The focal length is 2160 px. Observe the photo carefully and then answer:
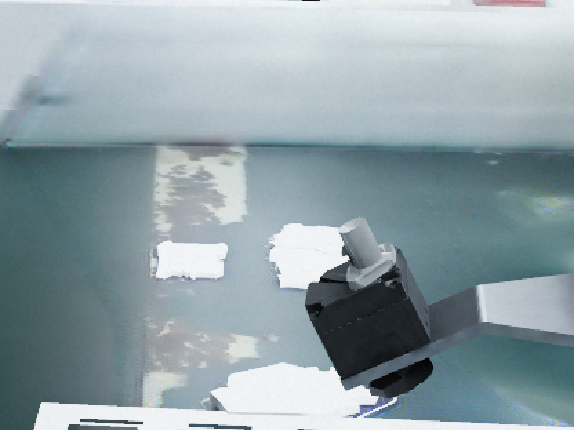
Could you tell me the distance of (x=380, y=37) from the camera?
3.568ft

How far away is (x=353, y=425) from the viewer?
79.3 centimetres

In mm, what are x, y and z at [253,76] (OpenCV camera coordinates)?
(-17, -70, 1087)

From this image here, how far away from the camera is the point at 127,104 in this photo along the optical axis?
1.084 m

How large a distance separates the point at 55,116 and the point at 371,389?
0.556m

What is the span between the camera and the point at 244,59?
42.67 inches

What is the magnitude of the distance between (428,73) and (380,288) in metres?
0.572

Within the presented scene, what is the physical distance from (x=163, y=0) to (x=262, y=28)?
0.169 feet

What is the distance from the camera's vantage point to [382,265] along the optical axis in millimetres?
537

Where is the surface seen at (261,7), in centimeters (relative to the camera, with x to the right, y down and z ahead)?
(-1.3, -10.4, 107.6)

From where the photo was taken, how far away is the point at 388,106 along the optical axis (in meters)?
1.100

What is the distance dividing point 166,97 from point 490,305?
21.94 inches

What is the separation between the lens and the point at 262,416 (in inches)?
31.32

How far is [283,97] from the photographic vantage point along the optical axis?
1.092 m

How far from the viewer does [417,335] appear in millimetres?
538

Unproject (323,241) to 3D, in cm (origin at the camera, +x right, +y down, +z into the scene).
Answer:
(1.6, 1.2, 97.0)
